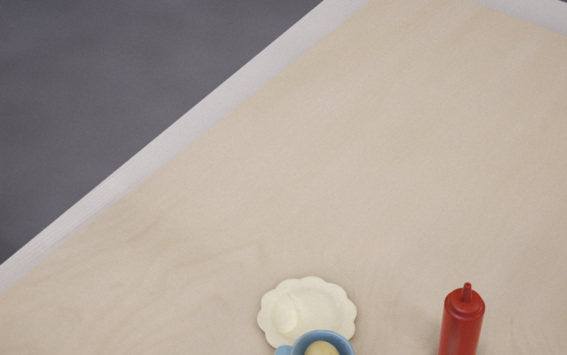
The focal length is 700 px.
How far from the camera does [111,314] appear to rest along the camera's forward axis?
697mm

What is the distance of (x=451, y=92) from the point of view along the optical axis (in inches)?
38.74

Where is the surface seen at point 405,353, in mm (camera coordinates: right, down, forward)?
(116, 166, 664)

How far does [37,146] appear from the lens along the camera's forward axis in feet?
6.74

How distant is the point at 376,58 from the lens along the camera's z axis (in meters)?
1.05

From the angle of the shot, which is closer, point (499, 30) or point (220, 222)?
point (220, 222)

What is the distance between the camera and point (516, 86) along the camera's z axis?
995mm

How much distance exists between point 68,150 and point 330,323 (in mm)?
1528

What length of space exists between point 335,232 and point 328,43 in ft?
1.32

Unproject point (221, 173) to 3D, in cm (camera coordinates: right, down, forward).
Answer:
(-7.6, -0.4, 85.4)

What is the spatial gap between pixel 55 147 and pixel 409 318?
1.59 m

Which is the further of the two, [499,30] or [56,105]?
[56,105]

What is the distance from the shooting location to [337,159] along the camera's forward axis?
87.5cm

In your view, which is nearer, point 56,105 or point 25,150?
point 25,150

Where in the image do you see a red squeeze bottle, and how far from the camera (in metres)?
(457, 334), 0.602 metres

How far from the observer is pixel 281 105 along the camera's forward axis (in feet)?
3.15

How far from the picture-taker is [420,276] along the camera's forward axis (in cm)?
73.4

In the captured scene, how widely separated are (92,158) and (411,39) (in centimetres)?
119.6
